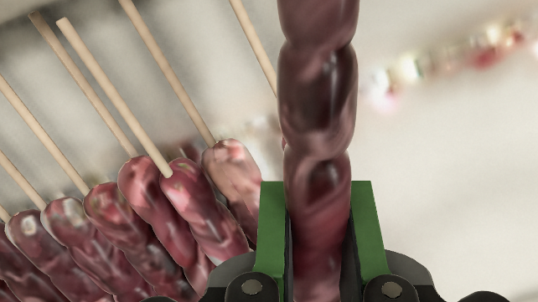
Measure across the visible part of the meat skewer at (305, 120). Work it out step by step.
Real span: about 1.9 cm
Edges: (278, 120), (355, 120)
Span in the image = 355 - 278 = 77 px
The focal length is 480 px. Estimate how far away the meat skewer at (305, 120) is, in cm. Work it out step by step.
Distance from the camera = focal length * real span / span in the image = 480 * 1.9 / 77 = 11.8 cm
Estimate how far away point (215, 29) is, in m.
0.192
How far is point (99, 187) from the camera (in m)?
0.219
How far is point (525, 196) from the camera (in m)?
0.240
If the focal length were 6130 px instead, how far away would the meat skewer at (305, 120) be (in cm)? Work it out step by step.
Distance from the camera = focal length * real span / span in the image = 6130 * 1.9 / 77 = 151.3 cm
